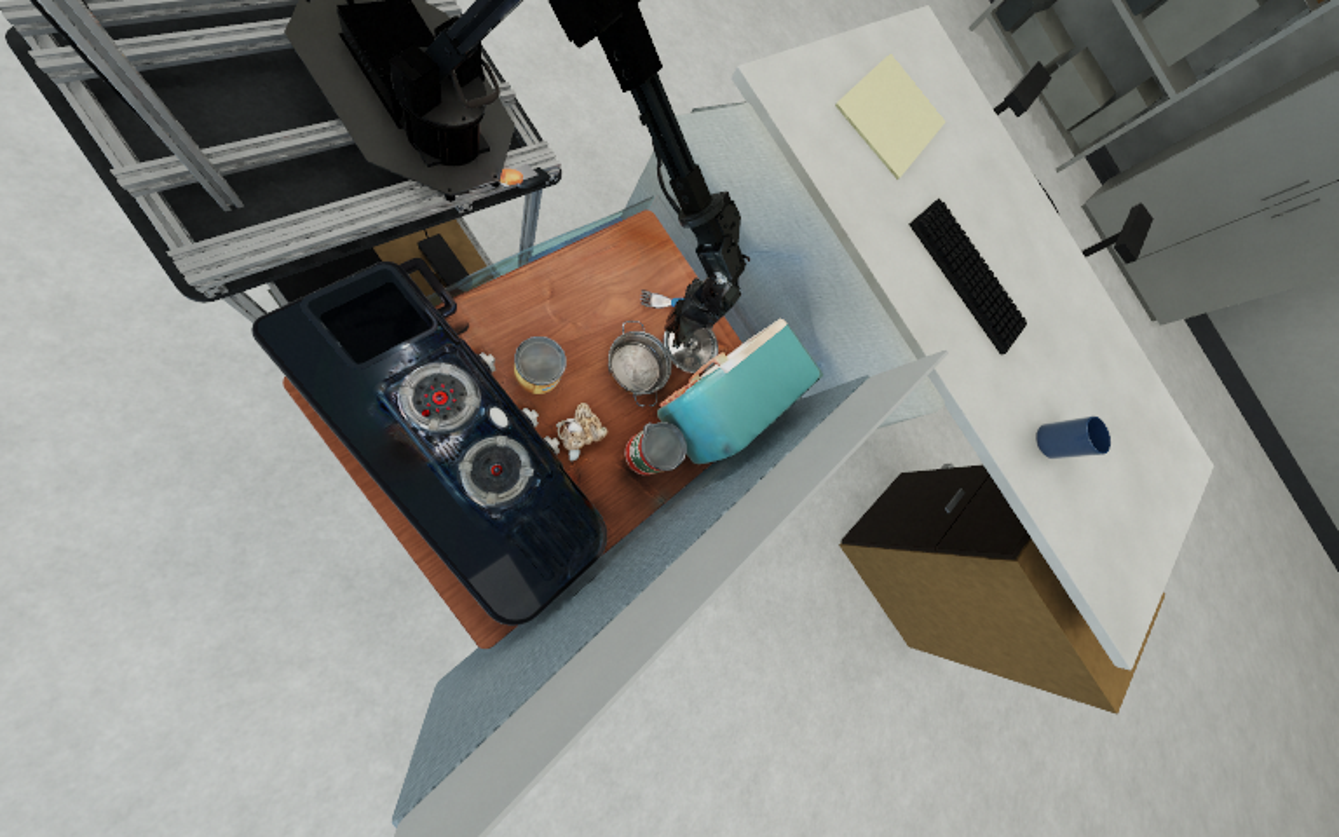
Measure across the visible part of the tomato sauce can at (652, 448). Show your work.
Real size ≈ 8.9 cm
Opposite edges: (626, 448), (686, 448)
Size in the image = 686 - 626 = 60 px
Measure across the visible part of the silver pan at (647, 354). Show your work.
Real size ≈ 9.9 cm
Opposite edges: (610, 345), (667, 378)
Size in the image = √((667 - 610)² + (378 - 345)²) = 66 px
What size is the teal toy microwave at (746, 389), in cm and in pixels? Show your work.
Real size ≈ 21.4 cm
Opposite edges: (683, 437), (803, 346)
Size in the image = √((803 - 683)² + (437 - 346)²) = 151 px
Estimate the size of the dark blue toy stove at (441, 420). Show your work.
Real size ≈ 46.9 cm
Opposite edges: (327, 285), (576, 580)
Size in the image = √((576 - 327)² + (580 - 285)²) = 386 px
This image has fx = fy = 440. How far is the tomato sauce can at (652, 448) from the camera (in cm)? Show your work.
Distance from the camera = focal length × real size / size in the image = 440 × 8.9 / 60 = 65.3 cm
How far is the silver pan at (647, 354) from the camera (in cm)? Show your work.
Distance from the camera = focal length × real size / size in the image = 440 × 9.9 / 66 = 66.0 cm
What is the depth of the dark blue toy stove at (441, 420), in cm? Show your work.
Distance from the camera = focal length × real size / size in the image = 440 × 46.9 / 386 = 53.5 cm
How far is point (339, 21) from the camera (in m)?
0.553
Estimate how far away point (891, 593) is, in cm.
152.3
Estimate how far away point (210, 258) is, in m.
0.480
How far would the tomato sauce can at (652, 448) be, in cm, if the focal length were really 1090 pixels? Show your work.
Distance from the camera = focal length × real size / size in the image = 1090 × 8.9 / 60 = 161.7 cm
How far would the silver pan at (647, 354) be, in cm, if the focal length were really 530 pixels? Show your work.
Distance from the camera = focal length × real size / size in the image = 530 × 9.9 / 66 = 79.5 cm
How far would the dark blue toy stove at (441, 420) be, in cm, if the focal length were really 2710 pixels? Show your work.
Distance from the camera = focal length × real size / size in the image = 2710 × 46.9 / 386 = 329.3 cm
